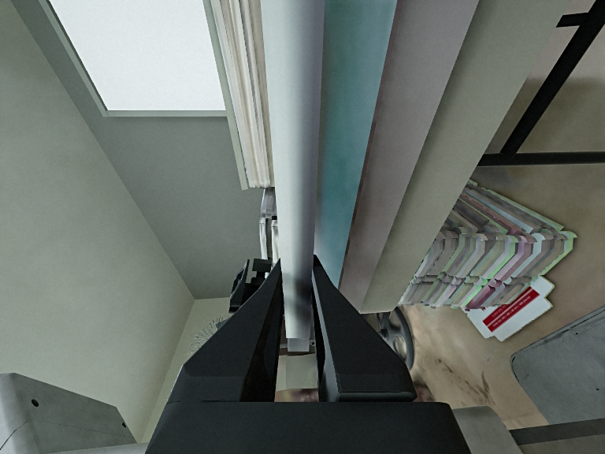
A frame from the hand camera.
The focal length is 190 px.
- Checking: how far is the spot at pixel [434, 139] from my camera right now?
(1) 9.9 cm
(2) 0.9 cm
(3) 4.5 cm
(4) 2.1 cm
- (1) 9.9 cm
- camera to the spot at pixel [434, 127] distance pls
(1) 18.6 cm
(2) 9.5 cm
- (2) 9.5 cm
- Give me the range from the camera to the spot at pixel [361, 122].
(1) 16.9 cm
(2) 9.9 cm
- (2) 9.9 cm
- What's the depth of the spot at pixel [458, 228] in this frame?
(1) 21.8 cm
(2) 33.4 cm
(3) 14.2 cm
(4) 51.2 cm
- (4) 51.2 cm
